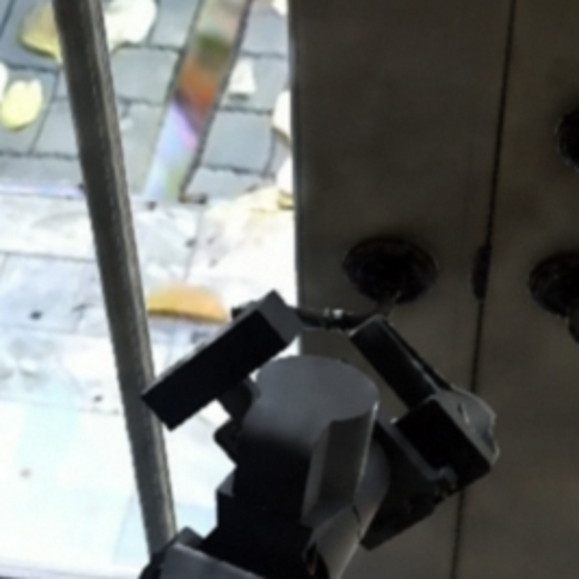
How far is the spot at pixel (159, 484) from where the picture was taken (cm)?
139.7
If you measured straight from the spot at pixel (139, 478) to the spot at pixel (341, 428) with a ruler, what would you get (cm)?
72.4
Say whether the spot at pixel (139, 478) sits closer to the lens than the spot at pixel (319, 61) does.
No
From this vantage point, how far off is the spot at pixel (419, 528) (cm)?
138.1
